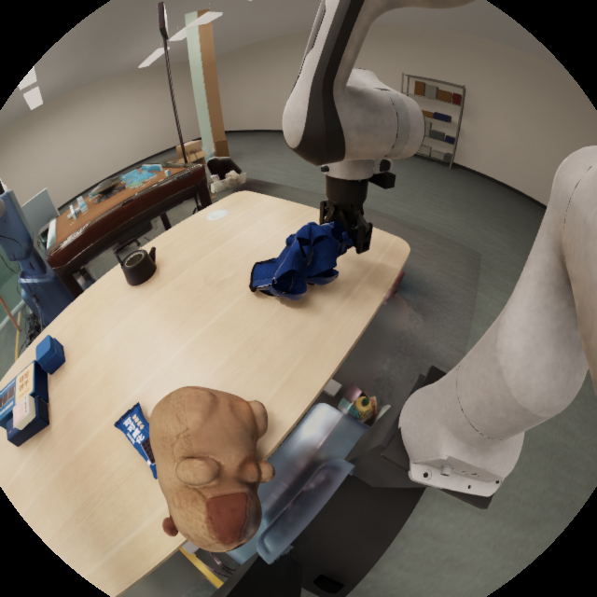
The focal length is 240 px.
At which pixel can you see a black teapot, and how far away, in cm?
(144,264), 52.2 cm

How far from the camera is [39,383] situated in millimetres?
295

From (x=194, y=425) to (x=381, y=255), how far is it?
533 millimetres

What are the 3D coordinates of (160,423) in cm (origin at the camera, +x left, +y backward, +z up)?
(15.0, -21.1, -13.5)

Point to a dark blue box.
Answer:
(47, 409)

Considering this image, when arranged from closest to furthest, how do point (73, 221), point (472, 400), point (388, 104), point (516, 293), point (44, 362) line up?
point (516, 293) < point (472, 400) < point (388, 104) < point (44, 362) < point (73, 221)

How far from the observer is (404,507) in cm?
62.2

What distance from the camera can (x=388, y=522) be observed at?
0.590 meters

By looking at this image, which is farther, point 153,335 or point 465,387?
point 153,335

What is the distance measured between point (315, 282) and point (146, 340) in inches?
14.18

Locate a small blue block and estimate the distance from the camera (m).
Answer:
(49, 356), 0.334 m

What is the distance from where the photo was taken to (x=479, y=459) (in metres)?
0.175

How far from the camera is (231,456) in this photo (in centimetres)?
20.6

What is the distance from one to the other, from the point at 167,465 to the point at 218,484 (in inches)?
2.37

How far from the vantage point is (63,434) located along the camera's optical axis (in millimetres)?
262

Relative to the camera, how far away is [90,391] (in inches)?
13.18

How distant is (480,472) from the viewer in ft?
0.606

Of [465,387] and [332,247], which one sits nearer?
[465,387]

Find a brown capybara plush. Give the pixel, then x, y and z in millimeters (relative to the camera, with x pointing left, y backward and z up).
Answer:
[210,501], at (84, -164, -193)

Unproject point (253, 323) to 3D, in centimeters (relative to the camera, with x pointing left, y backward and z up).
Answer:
(8.4, -44.6, -4.6)

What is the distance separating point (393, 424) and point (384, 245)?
445 mm

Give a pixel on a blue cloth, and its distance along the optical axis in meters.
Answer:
[315, 263], 0.430 meters
